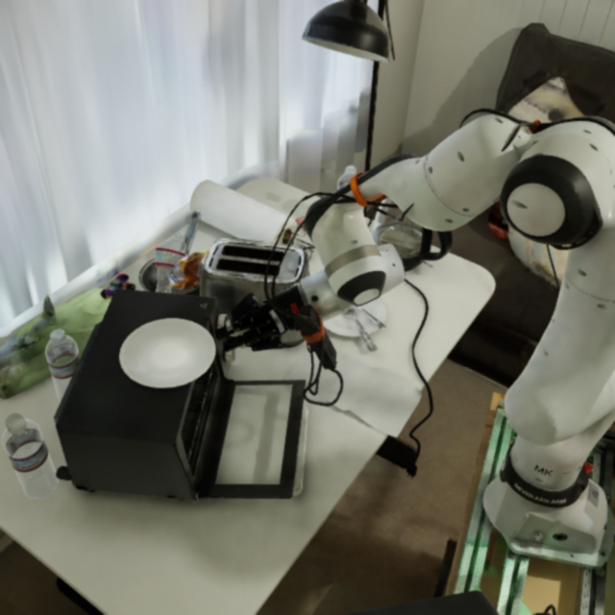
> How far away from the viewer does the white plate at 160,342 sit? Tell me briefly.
The depth is 1.28 m.
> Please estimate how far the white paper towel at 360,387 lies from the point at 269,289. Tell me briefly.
It's about 0.29 m.
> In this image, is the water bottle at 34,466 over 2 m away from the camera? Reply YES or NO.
NO.
